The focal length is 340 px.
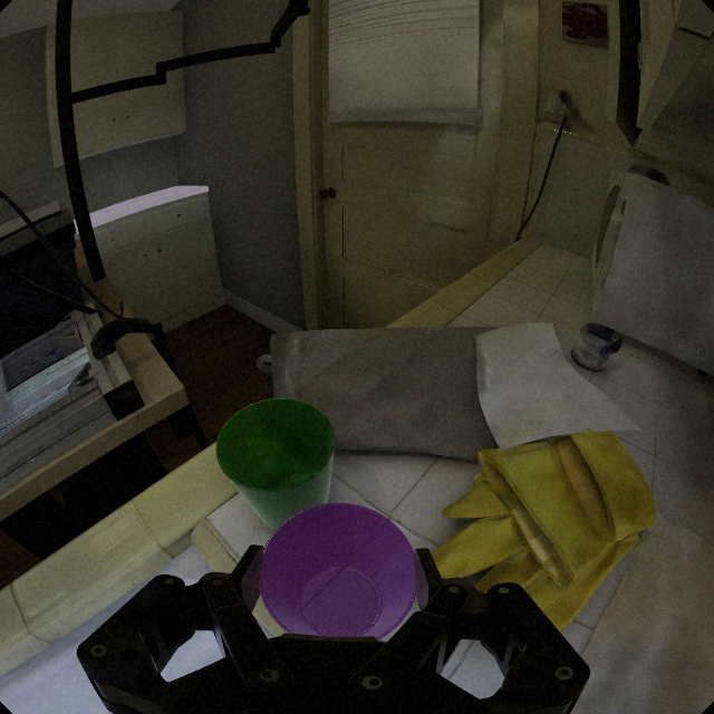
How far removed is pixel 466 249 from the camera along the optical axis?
1.119m

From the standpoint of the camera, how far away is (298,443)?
0.257 m

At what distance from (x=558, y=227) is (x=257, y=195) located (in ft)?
4.920

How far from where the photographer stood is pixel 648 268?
367mm

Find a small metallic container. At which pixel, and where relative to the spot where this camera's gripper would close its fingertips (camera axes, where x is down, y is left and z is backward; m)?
(589, 337), offset (-0.129, -0.314, -0.222)

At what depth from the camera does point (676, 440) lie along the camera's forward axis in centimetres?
28.2

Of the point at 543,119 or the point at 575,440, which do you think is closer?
the point at 575,440

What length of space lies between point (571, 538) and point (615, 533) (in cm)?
3.4

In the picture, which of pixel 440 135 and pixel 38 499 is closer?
pixel 38 499

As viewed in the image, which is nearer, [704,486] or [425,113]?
[704,486]

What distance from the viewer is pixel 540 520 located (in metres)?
0.184

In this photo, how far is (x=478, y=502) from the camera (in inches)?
8.42

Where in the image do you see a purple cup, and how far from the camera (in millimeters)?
(304, 589), 193 millimeters

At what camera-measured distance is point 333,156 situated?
1.288 meters

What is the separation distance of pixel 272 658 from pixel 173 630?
0.063 m

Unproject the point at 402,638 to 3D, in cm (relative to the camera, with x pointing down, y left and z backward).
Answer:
(7.9, -1.3, -7.3)

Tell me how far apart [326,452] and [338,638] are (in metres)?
0.157

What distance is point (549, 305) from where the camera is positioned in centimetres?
54.5

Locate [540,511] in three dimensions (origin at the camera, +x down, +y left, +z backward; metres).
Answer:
(0.103, -0.122, -0.189)

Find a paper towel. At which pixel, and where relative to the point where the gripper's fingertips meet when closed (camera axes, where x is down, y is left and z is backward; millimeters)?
[546, 392], offset (-69, -192, -140)
